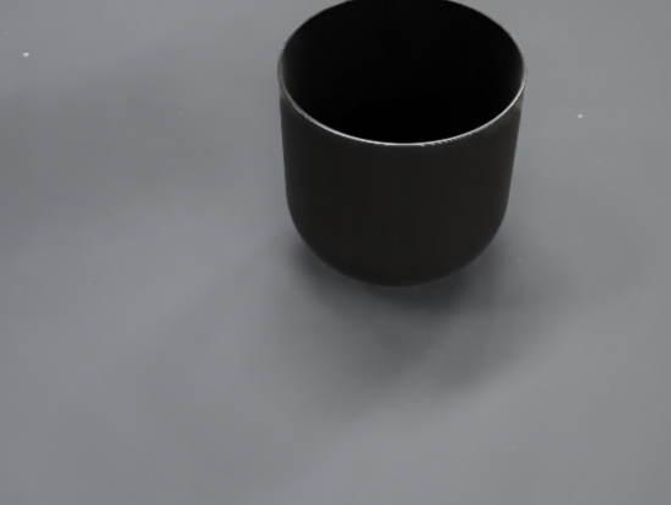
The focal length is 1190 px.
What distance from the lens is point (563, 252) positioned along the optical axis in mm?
289

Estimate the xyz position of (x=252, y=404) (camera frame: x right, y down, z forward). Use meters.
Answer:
(-0.018, 0.033, 0.258)

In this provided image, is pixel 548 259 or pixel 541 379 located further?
pixel 548 259

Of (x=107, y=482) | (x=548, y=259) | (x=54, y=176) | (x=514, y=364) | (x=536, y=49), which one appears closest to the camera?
(x=107, y=482)

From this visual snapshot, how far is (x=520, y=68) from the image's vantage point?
10.03 inches

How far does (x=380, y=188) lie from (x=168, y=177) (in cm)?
8.4

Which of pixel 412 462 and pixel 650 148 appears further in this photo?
pixel 650 148

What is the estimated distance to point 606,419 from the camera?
25.5 cm

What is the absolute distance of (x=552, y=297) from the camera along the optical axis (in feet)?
0.915

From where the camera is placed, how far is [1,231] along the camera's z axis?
0.296 m

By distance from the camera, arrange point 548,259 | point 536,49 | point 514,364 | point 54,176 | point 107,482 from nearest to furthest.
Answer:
point 107,482 < point 514,364 < point 548,259 < point 54,176 < point 536,49

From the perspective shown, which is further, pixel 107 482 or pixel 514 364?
pixel 514 364

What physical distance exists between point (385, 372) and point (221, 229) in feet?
0.197

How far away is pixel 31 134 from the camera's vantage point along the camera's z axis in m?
0.321

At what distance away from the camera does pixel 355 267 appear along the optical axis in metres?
0.264

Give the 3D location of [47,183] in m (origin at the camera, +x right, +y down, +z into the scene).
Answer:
(-0.075, -0.018, 0.308)

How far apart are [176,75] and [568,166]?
113mm

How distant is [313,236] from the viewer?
26.6 cm

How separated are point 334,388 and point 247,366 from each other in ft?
0.067

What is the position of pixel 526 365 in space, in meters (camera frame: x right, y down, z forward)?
(0.042, 0.025, 0.265)

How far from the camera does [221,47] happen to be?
0.347 metres

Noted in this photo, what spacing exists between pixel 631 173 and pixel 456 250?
0.233 ft
